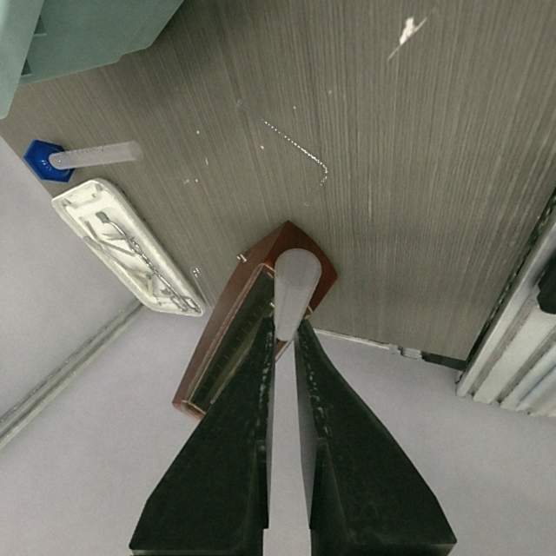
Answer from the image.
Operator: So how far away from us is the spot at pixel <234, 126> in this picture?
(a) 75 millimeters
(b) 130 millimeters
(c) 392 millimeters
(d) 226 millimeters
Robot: (d)
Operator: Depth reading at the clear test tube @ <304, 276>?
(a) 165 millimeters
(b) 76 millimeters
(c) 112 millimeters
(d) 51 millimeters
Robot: (b)
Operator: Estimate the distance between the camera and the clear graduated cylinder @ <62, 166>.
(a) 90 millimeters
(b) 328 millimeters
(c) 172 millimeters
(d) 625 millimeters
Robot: (b)
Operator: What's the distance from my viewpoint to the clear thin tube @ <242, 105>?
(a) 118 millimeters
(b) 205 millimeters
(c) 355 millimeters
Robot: (b)
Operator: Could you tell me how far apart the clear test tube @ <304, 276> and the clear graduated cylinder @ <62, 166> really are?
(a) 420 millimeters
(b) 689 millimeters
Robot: (a)
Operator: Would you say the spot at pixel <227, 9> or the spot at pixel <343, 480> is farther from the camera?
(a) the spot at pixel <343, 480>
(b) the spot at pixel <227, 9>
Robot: (b)
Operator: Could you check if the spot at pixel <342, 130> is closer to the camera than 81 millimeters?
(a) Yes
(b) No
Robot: (b)
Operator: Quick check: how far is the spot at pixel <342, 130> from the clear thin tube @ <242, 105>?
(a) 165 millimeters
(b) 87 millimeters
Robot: (b)
